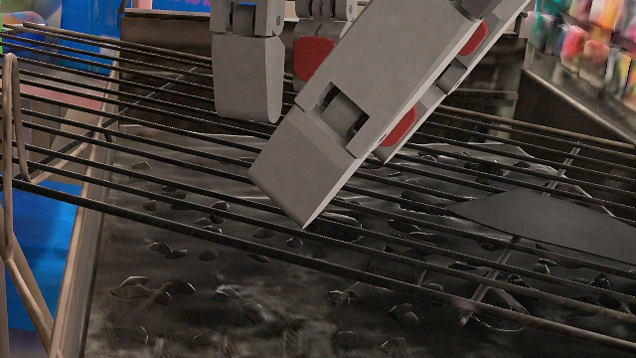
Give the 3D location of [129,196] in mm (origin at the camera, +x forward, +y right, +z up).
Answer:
(633, -123, -11)

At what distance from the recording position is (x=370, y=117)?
0.383 m

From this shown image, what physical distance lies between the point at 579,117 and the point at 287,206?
0.389m

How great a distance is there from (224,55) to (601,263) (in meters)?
0.257

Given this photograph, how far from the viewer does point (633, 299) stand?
1.363 ft

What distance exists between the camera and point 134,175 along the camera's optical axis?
0.503 metres

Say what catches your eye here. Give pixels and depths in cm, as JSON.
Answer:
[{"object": "metal scraper", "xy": [574, 232], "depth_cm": 47.4}, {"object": "wire grill grate", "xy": [499, 314], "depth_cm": 38.4}]

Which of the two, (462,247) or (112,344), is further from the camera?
(462,247)

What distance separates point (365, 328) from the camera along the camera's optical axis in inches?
19.19

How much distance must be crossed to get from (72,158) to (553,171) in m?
0.401

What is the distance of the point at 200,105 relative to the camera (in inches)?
32.64

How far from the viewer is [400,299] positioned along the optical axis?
0.511 metres

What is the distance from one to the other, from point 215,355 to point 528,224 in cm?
16.6

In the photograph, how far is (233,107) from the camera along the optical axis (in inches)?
21.98

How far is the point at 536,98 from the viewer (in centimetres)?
82.4

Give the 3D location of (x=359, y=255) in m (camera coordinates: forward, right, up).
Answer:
(0.561, 0.024, -0.044)

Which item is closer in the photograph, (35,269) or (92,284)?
(92,284)

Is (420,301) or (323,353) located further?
(420,301)
